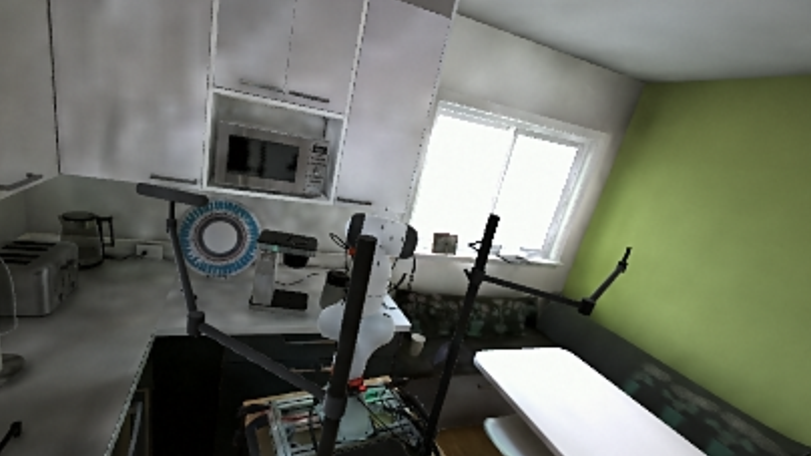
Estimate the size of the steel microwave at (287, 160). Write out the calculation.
True size ~ 47.5 cm
Endpoints: (217, 150), (326, 166)
Apparent size = sqrt((326 - 217)**2 + (166 - 150)**2) = 110 px
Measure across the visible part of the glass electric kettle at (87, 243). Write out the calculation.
True size ~ 26.6 cm
Endpoints: (87, 211), (87, 268)
Apparent size = 268 - 211 = 57 px
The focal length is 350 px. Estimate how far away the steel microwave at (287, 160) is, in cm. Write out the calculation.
Depth = focal length * true size / apparent size = 350 * 47.5 / 110 = 151.1 cm
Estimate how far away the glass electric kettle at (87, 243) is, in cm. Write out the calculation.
Depth = focal length * true size / apparent size = 350 * 26.6 / 57 = 163.3 cm
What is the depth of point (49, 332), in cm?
120.8
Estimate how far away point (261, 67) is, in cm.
139.6
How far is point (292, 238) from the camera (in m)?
1.592
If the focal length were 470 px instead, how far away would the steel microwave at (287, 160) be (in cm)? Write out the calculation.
Depth = focal length * true size / apparent size = 470 * 47.5 / 110 = 203.0 cm
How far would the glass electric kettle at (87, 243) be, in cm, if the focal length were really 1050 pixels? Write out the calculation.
Depth = focal length * true size / apparent size = 1050 * 26.6 / 57 = 490.0 cm
